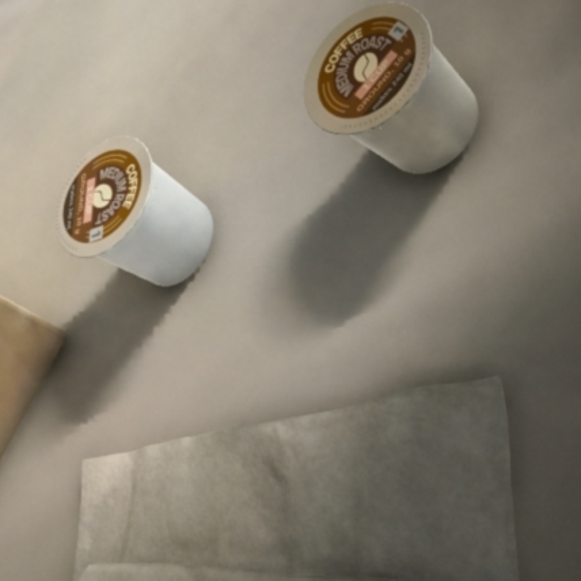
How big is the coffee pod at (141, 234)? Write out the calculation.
Actual span ≈ 6.0 cm
Endpoints: (74, 166), (185, 278)
Apparent span = √((185 − 74)² + (278 − 166)²) = 158 px
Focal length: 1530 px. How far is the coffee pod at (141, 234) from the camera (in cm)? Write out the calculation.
Depth = focal length × actual span / apparent span = 1530 × 6.0 / 158 = 58.1 cm
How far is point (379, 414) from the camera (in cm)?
50.2
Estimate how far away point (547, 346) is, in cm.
47.9
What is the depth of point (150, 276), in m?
0.587
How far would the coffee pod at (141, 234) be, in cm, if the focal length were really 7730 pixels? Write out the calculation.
Depth = focal length × actual span / apparent span = 7730 × 6.0 / 158 = 293.5 cm
